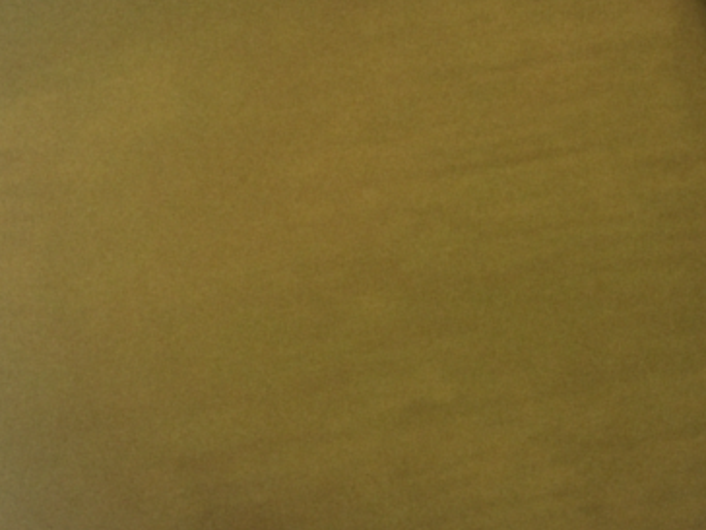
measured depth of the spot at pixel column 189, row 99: 198 mm.
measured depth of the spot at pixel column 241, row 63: 199 mm.
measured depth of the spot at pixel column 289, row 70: 200 mm.
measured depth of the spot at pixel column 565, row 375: 199 mm.
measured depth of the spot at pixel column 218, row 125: 198 mm.
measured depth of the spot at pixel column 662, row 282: 202 mm.
